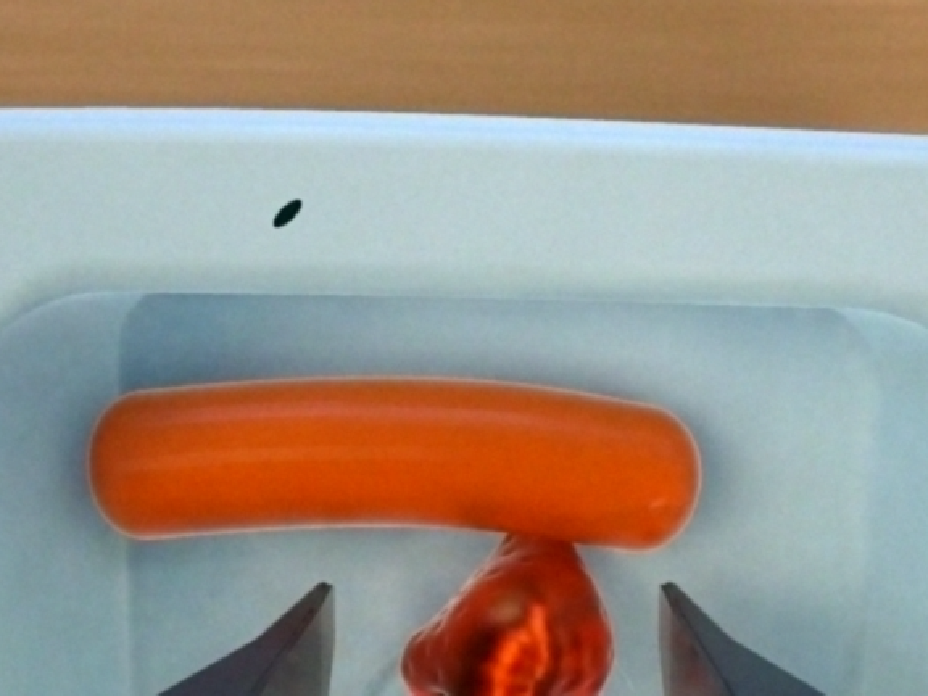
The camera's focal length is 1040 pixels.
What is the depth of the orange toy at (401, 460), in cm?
18.2
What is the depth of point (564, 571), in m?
0.189
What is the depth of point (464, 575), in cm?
21.4
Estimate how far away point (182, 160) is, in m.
0.139
